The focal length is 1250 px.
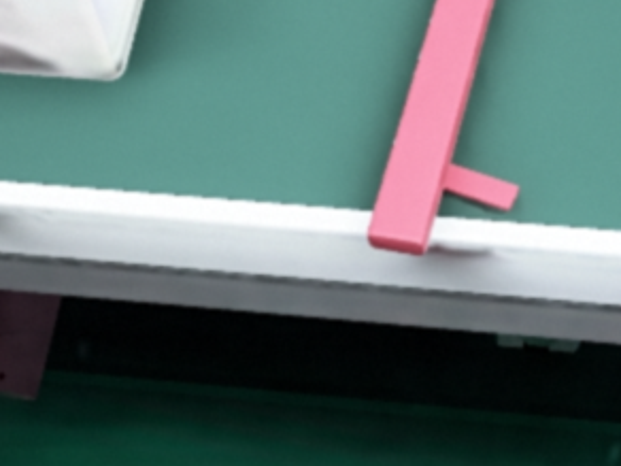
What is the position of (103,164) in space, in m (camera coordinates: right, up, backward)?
(-0.029, 0.010, -0.177)

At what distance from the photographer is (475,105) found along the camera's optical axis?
17.7 cm

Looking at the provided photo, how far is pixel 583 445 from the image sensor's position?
0.552 m

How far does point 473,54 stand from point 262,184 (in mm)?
35

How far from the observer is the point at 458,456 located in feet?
1.820

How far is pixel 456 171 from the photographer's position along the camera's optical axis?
0.555ft

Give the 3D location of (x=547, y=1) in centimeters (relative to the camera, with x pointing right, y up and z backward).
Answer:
(3.5, 3.5, -18.4)

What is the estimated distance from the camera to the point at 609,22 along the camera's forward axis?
0.596 feet

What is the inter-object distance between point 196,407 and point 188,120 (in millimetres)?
410

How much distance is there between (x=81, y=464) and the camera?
56.9 cm

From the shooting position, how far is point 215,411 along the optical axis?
1.888 ft

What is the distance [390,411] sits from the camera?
0.568 metres

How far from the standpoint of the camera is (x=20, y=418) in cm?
58.3

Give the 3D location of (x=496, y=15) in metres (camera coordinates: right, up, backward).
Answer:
(0.028, 0.032, -0.184)
